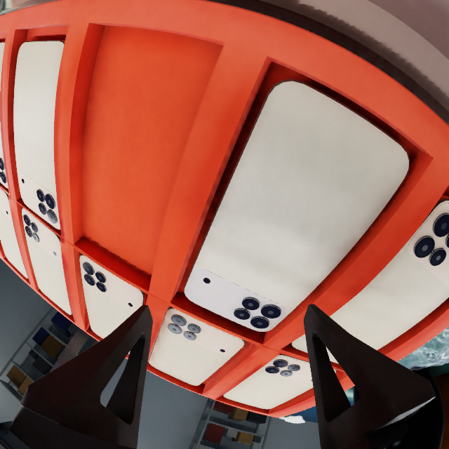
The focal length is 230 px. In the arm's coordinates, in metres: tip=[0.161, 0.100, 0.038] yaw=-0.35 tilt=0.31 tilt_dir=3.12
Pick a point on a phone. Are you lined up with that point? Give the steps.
Phone: at (330, 161)
Where the gripper would land: (244, 268)
Offset right in the image ≈ 0.036 m
Offset up in the image ≈ 0.074 m
Image right, in the arm's axes = (cos(yaw), sin(yaw)) = (cos(-0.35), sin(-0.35)) = (0.939, -0.343)
Image up, in the arm's axes = (-sin(yaw), cos(yaw)) = (0.343, 0.939)
Move = offset right · image right + offset up · image up = 0.036 · (0.939, -0.343) + 0.074 · (0.343, 0.939) = (0.059, 0.057) m
Target = tip + move = (0.161, 0.100) + (0.059, 0.057) = (0.220, 0.157) m
Length of the move = √(0.059² + 0.057²) = 0.082 m
Lined up (within 0.02 m)? 0.082 ≥ 0.02, so no
